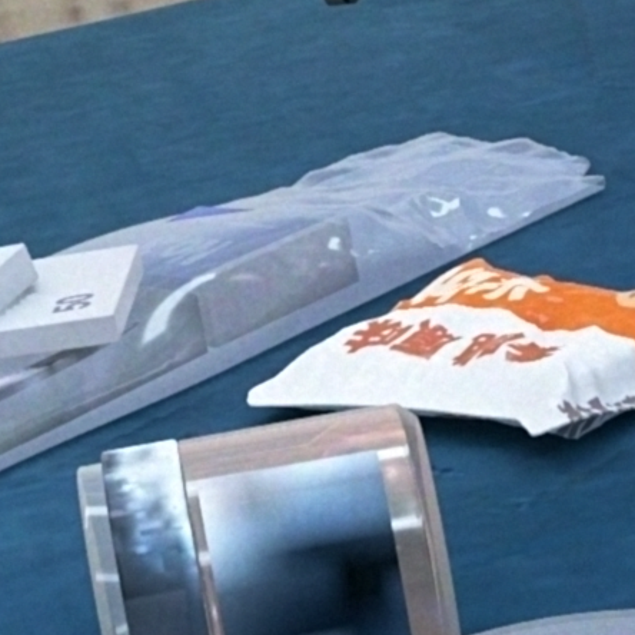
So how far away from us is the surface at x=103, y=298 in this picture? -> 1194 millimeters
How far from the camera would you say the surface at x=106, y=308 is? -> 1185 millimeters
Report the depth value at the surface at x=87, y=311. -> 1186 millimeters
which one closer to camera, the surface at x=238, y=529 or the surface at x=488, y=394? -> the surface at x=238, y=529
